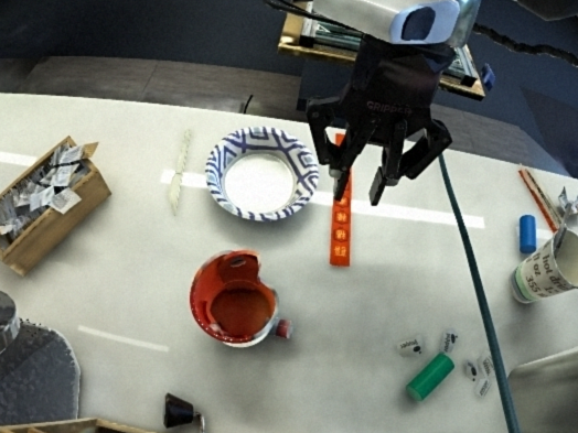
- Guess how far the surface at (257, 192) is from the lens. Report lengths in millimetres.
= 487
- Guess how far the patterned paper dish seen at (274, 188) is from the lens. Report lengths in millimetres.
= 493
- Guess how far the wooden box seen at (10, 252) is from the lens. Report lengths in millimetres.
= 341
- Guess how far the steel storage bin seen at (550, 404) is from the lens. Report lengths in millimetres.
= 295
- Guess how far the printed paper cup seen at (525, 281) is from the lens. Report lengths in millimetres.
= 419
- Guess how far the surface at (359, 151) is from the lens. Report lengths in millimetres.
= 301
